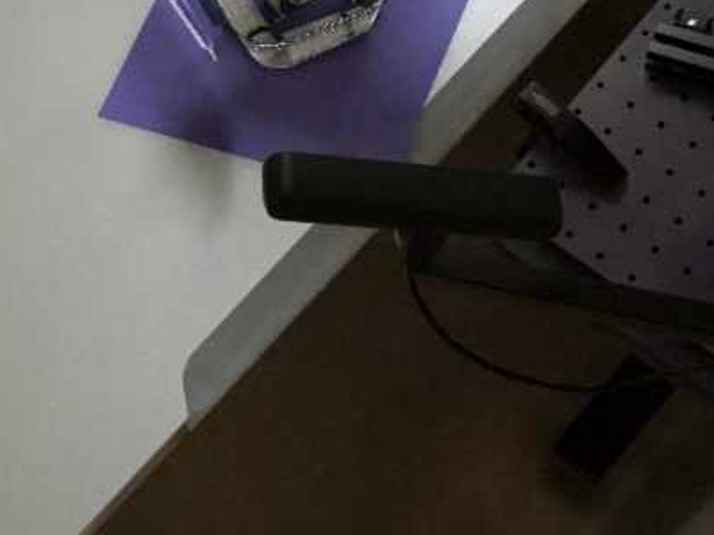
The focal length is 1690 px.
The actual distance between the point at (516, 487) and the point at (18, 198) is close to 0.83 m.
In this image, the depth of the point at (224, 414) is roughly 2.09 m.
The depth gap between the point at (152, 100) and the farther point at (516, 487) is 0.58 m.
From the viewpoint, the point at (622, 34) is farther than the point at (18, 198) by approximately 0.84 m.
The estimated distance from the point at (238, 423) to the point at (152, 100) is 0.72 m.
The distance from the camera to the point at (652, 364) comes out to 1.31 m.
